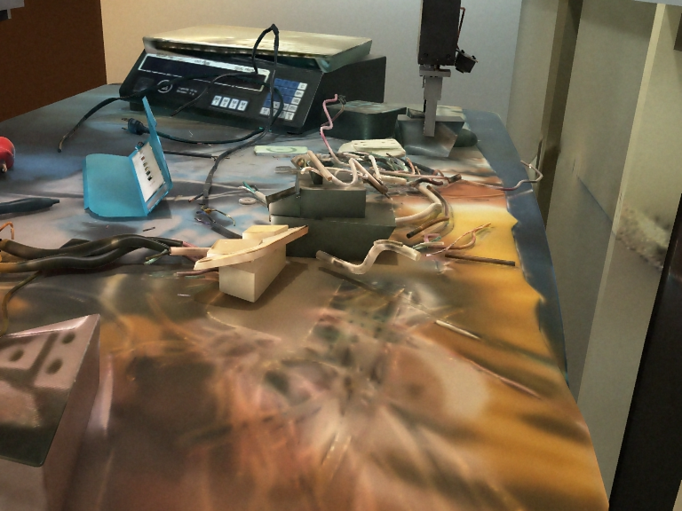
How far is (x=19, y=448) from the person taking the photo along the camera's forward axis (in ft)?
0.924

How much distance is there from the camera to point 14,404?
1.016 feet

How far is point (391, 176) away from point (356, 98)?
0.433 m

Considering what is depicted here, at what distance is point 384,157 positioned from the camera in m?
0.860

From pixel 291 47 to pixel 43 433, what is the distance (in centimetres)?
87.6

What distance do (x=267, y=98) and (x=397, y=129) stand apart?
8.37 inches

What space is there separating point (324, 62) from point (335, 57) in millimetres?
22

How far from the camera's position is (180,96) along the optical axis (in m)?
1.083

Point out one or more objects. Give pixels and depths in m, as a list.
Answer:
- blue handled screwdriver (11,207): 0.645 m
- blue lamp casing (123,176): 0.768 m
- dark cord (78,125): 0.999 m
- cream wall switch (243,257): 0.483 m

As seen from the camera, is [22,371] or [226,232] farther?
[226,232]

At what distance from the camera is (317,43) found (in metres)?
1.129

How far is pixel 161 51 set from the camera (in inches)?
44.31

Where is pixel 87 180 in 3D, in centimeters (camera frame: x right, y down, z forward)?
(-26.2, -7.7, 73.5)

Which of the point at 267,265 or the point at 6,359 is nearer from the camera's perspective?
the point at 6,359

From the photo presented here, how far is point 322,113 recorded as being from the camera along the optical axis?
1.011 metres

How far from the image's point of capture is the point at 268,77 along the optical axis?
105.1 cm

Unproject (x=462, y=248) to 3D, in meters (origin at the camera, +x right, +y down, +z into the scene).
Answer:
(0.105, -0.006, 0.616)

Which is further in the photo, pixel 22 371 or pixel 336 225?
pixel 336 225
